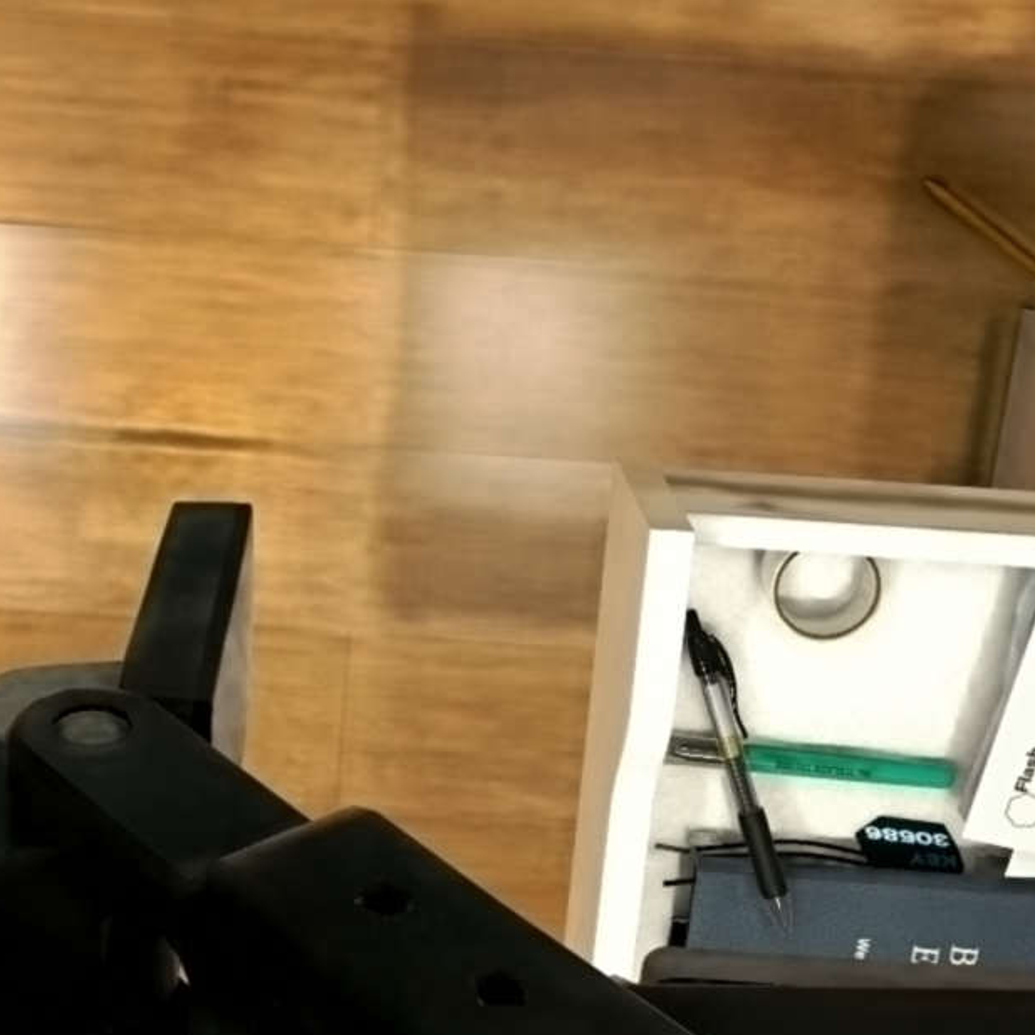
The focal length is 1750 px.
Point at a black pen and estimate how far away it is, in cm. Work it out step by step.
Location: (765, 856)
Edge pixels: (695, 609), (791, 932)
Apparent size = sqrt((791 - 695)**2 + (932 - 609)**2) = 337 px
True size ~ 14.2 cm
Distance = focal length * true size / apparent size = 1750 * 14.2 / 337 = 73.7 cm
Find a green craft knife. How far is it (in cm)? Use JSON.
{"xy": [826, 764], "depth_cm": 73.5}
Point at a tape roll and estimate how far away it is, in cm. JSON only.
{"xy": [814, 628], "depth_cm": 71.2}
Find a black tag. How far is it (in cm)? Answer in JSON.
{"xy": [936, 841], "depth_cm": 75.4}
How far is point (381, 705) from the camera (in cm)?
126.9
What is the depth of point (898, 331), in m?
1.18
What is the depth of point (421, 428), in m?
1.21
